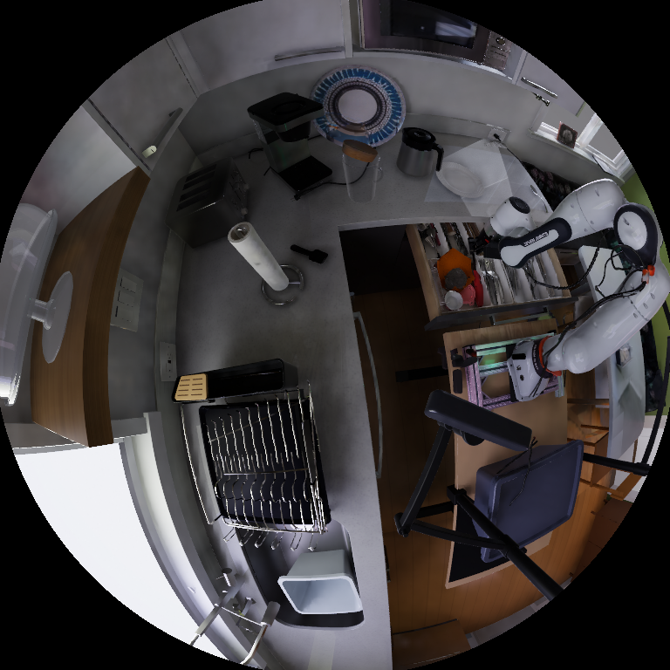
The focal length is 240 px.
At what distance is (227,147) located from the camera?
32.69 inches

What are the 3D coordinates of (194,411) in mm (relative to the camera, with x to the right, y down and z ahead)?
(-473, 256, 667)

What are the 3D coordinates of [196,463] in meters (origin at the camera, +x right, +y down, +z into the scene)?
(-0.476, 0.443, 0.631)

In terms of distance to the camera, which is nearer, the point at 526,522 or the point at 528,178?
the point at 526,522

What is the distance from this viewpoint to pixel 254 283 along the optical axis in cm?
73.3

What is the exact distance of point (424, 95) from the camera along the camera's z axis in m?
0.640

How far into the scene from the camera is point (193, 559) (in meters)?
0.427

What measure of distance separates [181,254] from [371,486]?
1.080m

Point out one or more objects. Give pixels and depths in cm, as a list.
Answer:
- white plate (455, 182): 75.8 cm
- plastic container (311, 584): 63.8 cm
- toaster (205, 203): 59.9 cm
- cutlery drawer (544, 304): 67.7 cm

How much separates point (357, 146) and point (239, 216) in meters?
0.468

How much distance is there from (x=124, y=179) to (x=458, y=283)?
101.9 cm

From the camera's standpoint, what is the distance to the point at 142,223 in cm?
55.2

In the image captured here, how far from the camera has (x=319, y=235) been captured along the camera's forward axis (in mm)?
748

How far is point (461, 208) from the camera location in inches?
28.82

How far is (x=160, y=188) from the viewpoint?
2.023 ft

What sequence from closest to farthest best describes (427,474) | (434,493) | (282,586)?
1. (427,474)
2. (282,586)
3. (434,493)

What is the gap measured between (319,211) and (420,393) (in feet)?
4.172

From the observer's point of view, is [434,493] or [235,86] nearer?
[235,86]
